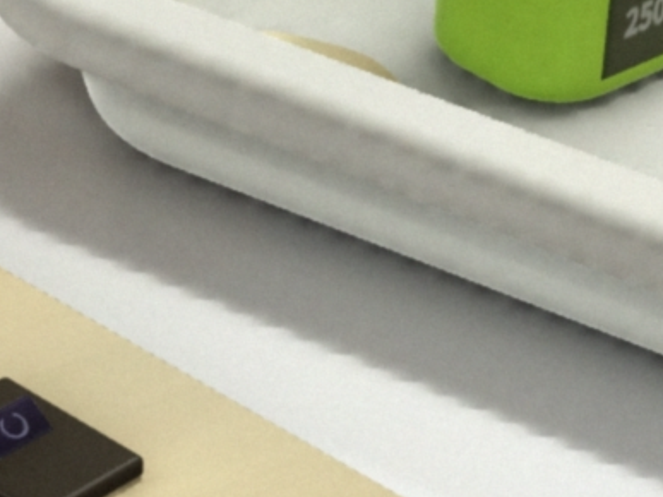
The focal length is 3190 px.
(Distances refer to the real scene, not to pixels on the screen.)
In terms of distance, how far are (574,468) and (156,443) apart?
69 millimetres

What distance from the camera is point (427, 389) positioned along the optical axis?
40.2 centimetres

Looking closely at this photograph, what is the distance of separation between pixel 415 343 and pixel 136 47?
5.3cm

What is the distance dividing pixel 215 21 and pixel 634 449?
79 mm

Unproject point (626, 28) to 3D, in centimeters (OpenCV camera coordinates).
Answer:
(4.2, -3.1, 45.1)

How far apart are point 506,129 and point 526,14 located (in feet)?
0.173

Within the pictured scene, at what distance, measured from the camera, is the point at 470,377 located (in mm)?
405

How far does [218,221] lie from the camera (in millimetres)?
435

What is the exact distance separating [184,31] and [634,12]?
0.073m

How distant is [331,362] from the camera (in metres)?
0.407

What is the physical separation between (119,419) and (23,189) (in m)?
0.101

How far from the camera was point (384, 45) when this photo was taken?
0.468m

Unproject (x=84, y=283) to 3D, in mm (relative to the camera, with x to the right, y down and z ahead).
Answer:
(-32, 5, 420)

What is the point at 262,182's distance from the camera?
1.409 feet

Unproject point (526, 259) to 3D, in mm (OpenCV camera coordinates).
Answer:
(25, 1, 407)

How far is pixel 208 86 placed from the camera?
41.0cm

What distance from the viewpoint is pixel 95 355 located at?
35.4cm

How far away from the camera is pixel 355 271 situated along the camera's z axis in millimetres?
425
